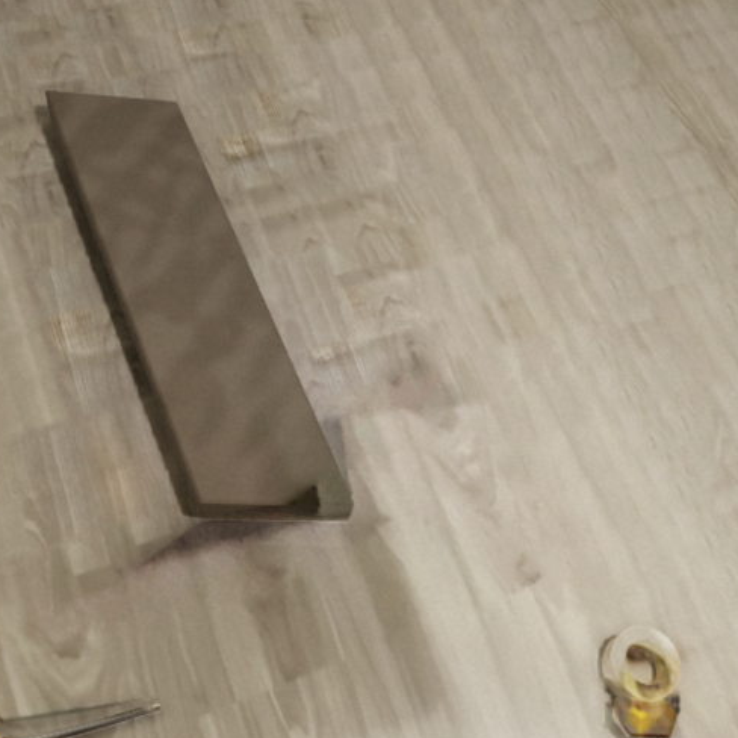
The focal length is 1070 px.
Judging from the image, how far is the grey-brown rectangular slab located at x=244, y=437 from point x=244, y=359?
Around 0.092 meters, point to point.
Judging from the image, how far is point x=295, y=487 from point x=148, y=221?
Around 0.362 meters, point to point.
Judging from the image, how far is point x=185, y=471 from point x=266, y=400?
Around 0.111 meters, point to point.
